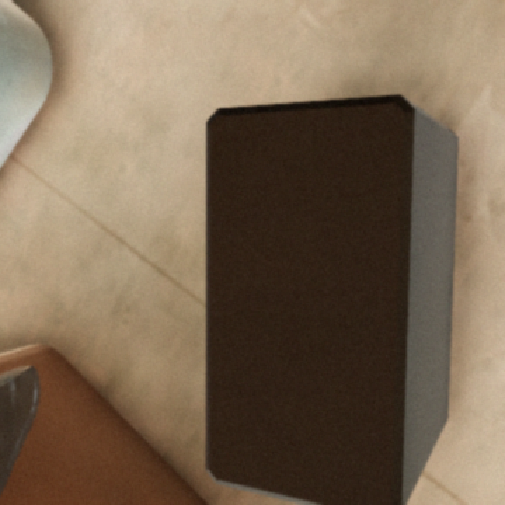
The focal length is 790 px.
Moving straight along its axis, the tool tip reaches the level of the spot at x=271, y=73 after 14.4 cm.
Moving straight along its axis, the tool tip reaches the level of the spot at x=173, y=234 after 14.6 cm.
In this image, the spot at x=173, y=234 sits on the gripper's left.
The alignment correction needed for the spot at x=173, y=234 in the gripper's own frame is 4.3 cm left and 1.2 cm down.
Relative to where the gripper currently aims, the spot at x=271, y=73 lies 0.9 cm left and 4.3 cm up.
